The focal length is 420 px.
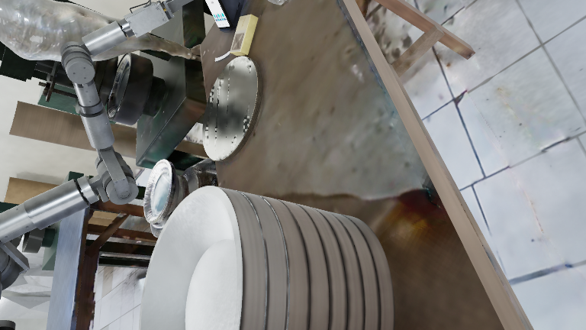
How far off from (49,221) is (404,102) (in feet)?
3.003

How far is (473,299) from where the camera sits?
1.467 ft

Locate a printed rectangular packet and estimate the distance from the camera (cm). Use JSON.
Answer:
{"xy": [243, 36], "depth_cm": 97.6}

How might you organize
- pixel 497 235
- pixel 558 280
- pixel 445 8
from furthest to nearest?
pixel 445 8 > pixel 497 235 > pixel 558 280

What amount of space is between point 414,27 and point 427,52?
143 mm

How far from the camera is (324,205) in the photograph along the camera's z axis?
2.180ft

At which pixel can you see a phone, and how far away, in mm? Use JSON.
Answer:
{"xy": [225, 20], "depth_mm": 1054}

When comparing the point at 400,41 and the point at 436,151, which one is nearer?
the point at 436,151

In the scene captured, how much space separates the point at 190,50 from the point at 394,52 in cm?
84.5

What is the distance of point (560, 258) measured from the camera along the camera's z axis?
110.0 centimetres

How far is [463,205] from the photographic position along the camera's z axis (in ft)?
3.487

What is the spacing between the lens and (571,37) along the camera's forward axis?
119.5 centimetres

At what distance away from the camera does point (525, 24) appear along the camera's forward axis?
1311mm

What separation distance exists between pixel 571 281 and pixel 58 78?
62.28 inches

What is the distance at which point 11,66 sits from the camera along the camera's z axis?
1282 mm

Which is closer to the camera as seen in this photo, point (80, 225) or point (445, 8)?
point (445, 8)

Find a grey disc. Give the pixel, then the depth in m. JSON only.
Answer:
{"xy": [233, 121], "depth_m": 0.942}

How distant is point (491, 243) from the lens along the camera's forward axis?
1.250m

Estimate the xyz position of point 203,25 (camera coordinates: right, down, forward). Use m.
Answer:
(-0.334, -0.518, 1.570)

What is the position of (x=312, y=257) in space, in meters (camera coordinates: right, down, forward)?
(0.020, 0.092, 0.423)
